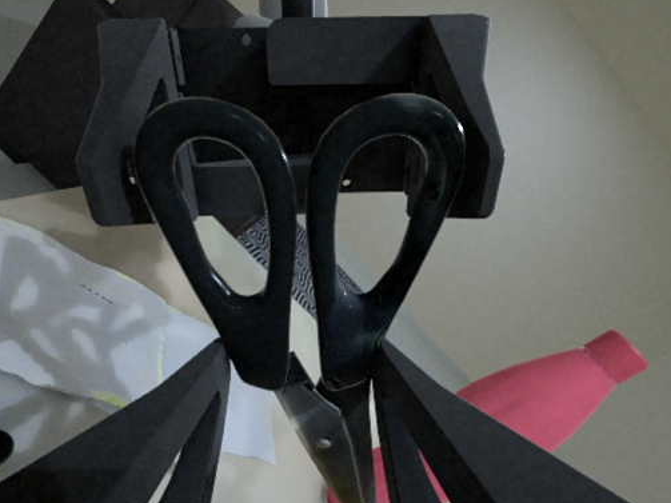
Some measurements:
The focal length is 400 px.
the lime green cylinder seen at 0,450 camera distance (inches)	7.0
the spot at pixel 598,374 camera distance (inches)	12.2
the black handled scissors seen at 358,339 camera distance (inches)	4.1
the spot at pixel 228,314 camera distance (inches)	3.9
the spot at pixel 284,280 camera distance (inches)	3.7
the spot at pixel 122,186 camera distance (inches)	3.4
